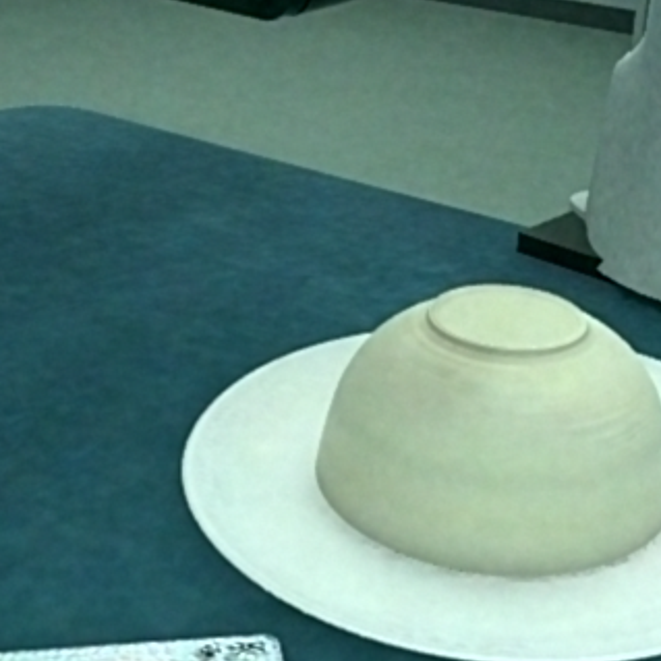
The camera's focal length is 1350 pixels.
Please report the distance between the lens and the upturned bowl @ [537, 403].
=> 38.2 cm
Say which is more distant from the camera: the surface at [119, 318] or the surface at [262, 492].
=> the surface at [119, 318]
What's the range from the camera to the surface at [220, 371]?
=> 52.1 cm
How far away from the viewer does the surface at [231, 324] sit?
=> 56.1 cm
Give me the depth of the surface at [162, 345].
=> 54.1 cm
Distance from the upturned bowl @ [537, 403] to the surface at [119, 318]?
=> 23.5 cm
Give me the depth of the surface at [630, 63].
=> 61.5 cm
